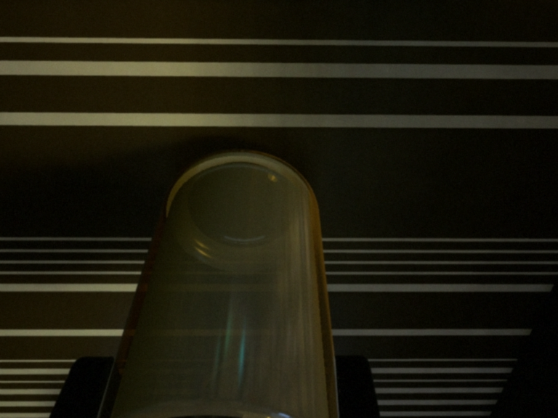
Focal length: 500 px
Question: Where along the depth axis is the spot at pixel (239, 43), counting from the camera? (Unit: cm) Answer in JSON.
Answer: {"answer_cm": 12.2}

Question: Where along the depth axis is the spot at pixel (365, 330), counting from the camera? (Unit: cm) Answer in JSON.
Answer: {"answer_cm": 18.9}

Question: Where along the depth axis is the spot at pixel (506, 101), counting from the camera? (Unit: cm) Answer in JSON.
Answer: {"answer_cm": 13.3}

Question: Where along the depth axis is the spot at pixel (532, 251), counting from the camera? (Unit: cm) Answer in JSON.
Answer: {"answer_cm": 16.5}

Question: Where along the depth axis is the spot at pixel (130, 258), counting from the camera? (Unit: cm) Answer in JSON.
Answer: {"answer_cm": 16.5}

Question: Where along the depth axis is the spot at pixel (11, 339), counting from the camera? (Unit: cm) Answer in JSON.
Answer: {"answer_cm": 18.9}

